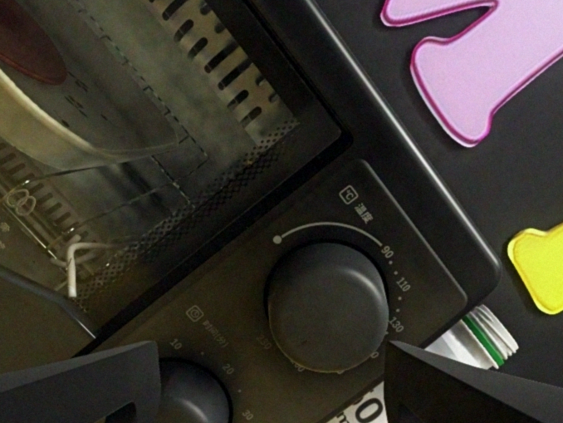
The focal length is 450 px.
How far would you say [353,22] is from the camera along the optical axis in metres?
0.56

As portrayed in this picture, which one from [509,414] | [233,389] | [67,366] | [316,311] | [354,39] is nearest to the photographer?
[509,414]

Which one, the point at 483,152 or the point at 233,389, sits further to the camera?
the point at 483,152

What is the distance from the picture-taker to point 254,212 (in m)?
0.14

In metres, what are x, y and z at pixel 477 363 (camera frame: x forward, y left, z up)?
(0.277, -0.125, -0.097)

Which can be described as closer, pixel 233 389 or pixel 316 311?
pixel 316 311

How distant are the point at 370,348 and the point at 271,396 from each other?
0.04m

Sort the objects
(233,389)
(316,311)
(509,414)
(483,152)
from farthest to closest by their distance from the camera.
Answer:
(483,152)
(233,389)
(316,311)
(509,414)

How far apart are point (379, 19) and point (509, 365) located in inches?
22.90

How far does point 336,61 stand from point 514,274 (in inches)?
25.74

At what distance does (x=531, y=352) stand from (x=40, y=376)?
824mm

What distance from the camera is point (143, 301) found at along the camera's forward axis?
15.1 centimetres

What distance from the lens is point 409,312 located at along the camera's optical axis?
139mm

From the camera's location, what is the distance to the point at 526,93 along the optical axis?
576 millimetres

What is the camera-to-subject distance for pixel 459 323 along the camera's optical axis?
11.52 inches

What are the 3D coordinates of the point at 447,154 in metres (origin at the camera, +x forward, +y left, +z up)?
(0.600, -0.225, 0.075)

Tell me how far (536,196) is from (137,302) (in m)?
0.63

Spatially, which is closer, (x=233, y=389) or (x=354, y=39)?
(x=233, y=389)

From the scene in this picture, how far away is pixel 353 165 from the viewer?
13.1 cm

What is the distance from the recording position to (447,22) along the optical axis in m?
0.55

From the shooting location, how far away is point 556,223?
2.111 feet

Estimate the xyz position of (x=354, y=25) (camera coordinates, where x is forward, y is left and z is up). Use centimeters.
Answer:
(55.7, -9.0, 22.6)
